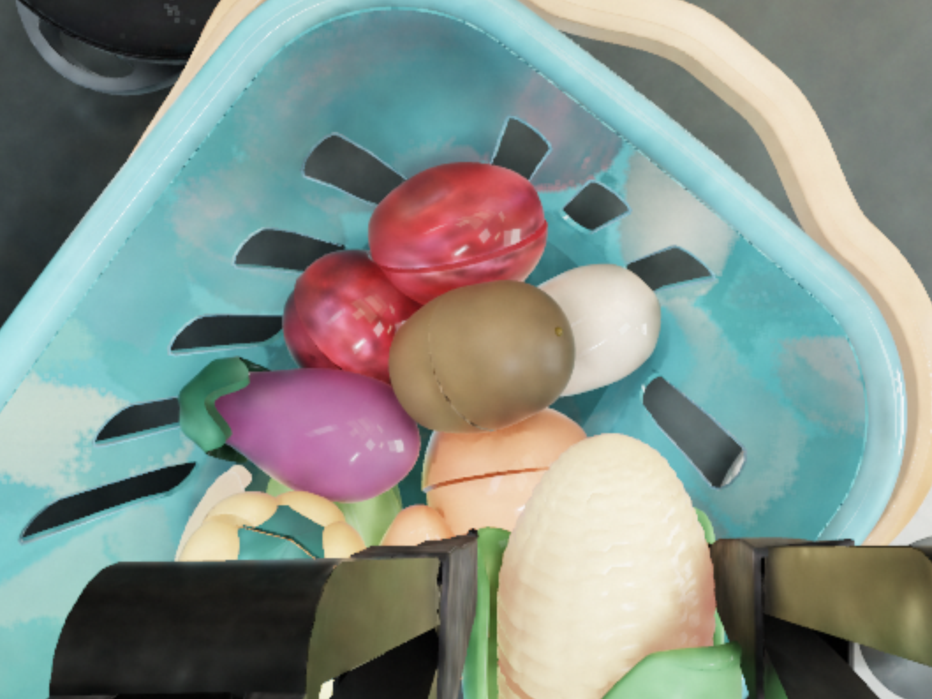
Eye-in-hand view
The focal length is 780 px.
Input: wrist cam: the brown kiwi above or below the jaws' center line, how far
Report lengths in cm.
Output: 1.8 cm up
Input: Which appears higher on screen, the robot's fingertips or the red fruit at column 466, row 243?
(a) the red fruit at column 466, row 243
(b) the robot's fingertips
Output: (a) the red fruit at column 466, row 243
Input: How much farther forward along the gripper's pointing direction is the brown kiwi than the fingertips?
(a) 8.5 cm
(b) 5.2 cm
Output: (a) 8.5 cm
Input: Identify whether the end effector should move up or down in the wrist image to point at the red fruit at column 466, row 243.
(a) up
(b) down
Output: (a) up
